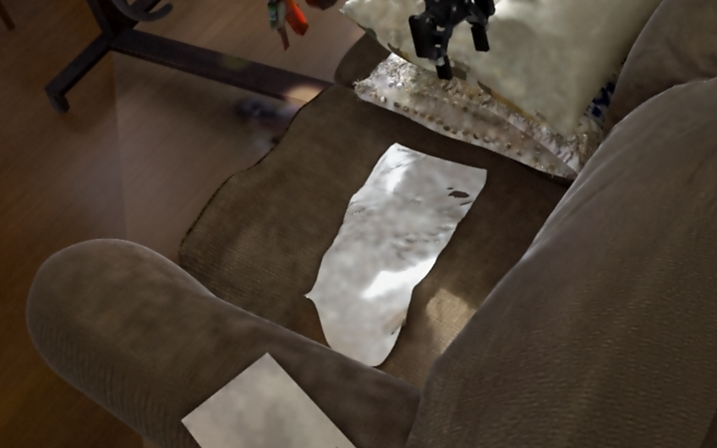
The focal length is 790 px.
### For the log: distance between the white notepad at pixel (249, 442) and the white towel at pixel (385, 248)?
~0.50 m.

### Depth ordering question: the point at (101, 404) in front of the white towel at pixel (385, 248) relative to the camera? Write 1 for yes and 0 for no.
1

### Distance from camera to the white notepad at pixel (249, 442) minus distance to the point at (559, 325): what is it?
~0.12 m.

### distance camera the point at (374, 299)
~1.27 m.

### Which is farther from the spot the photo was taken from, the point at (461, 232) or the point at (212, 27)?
The point at (212, 27).

